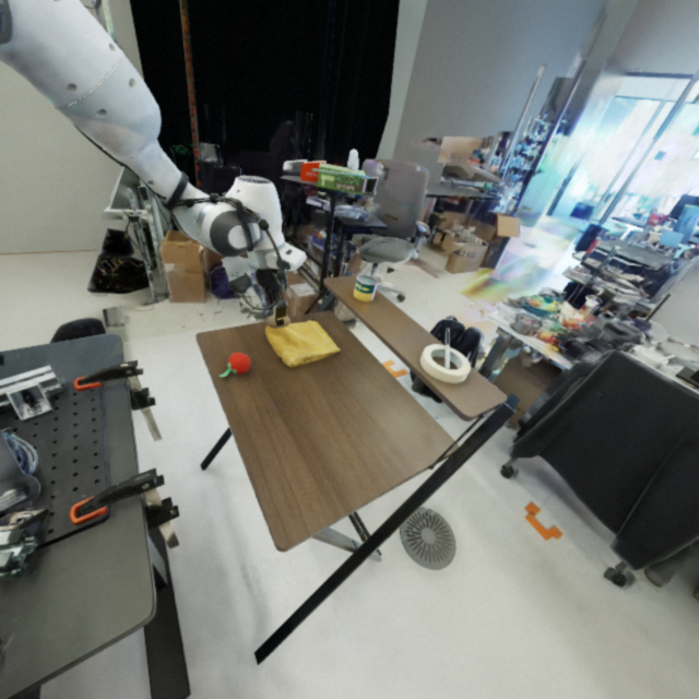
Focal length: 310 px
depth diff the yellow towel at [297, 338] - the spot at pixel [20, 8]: 23.7 inches
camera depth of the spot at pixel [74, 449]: 19.4 inches
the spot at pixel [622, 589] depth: 47.5 inches
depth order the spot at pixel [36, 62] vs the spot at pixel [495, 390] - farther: the spot at pixel [495, 390]
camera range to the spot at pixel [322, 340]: 36.4 inches
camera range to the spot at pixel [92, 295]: 81.7 inches
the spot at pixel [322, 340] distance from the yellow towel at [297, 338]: 3.0 inches
